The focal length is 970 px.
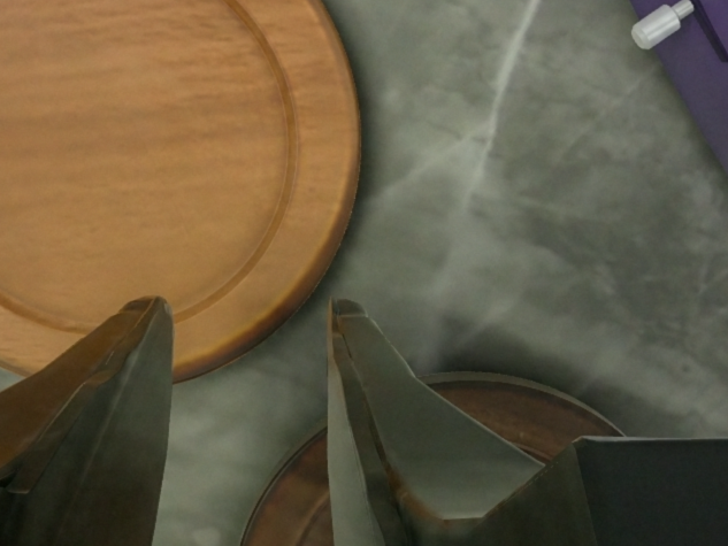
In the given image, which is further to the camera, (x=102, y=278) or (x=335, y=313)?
(x=102, y=278)

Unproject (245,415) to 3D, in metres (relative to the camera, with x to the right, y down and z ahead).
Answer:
(-0.023, 0.028, 0.191)

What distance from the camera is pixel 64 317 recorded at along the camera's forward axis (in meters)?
0.179

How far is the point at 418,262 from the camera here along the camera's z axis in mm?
187

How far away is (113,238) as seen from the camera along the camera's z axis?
0.176m

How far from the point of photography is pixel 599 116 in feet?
0.601

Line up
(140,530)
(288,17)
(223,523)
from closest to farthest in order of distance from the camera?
(140,530) < (288,17) < (223,523)

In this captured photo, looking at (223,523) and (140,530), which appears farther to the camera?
(223,523)

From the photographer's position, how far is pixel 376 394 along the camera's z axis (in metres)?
0.100

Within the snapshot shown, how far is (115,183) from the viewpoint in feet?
0.572

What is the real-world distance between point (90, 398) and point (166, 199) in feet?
0.281

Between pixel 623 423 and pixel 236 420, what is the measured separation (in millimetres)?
77

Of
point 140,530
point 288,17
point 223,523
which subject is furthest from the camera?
point 223,523

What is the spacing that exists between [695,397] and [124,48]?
12.8 cm

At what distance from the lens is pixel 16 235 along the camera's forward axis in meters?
0.175

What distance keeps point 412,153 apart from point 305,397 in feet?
0.170

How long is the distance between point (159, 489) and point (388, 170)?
77 millimetres

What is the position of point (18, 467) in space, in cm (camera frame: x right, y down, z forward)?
(-2.8, 1.6, 7.9)

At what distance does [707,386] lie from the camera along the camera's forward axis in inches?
7.67

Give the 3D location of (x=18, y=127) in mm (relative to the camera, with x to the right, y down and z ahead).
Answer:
(-61, -26, 171)

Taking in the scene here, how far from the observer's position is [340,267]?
0.186m

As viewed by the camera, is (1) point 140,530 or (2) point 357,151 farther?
(2) point 357,151

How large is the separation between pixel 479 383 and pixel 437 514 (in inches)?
4.84
